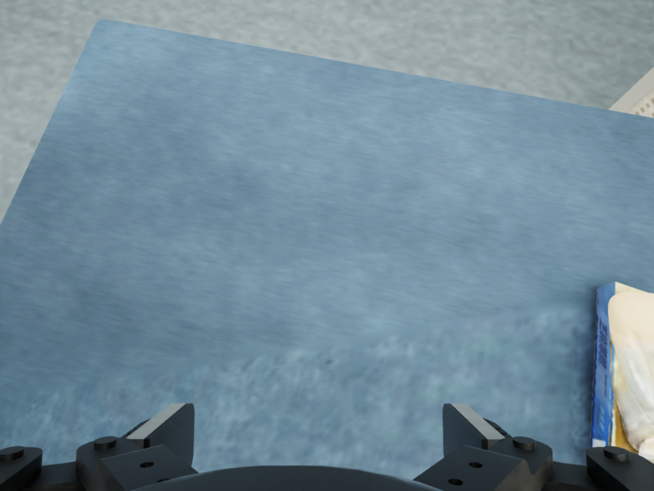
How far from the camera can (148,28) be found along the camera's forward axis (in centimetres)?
42.5

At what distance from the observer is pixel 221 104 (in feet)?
1.308

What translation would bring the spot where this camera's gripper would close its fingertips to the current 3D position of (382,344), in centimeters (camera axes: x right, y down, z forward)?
(4.7, 1.4, 18.3)

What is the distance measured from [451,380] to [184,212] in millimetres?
259

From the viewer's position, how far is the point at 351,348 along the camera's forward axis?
1.092 feet

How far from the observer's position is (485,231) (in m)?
0.362

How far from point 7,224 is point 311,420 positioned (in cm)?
30.4

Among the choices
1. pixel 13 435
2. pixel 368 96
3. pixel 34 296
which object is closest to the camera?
pixel 13 435

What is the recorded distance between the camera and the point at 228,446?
1.023 feet

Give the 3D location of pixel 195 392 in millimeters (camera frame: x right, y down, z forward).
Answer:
(-100, 112, 323)

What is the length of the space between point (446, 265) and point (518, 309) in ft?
0.218

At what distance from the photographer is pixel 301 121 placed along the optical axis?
39.4 centimetres

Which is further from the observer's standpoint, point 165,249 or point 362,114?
point 362,114

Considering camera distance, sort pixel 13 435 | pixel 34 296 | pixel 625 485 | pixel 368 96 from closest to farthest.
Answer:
pixel 625 485, pixel 13 435, pixel 34 296, pixel 368 96

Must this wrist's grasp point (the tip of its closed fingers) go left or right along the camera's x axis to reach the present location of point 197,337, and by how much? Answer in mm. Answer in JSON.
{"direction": "left", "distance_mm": 100}

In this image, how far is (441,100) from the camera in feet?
1.316

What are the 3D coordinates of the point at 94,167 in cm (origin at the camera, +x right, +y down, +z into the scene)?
(-20.8, -7.0, 37.9)

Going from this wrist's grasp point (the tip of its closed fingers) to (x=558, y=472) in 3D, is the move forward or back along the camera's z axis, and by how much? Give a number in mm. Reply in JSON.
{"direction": "back", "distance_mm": 52}

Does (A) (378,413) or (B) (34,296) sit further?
(B) (34,296)

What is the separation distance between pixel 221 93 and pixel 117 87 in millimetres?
99

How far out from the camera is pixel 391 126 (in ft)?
1.288

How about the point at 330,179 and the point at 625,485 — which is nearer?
the point at 625,485

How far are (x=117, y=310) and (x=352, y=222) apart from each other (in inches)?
8.10

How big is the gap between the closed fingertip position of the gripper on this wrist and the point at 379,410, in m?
0.184

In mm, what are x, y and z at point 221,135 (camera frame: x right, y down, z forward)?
(-97, -101, 389)

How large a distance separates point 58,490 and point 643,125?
49.2 cm

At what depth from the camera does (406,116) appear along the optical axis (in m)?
0.396
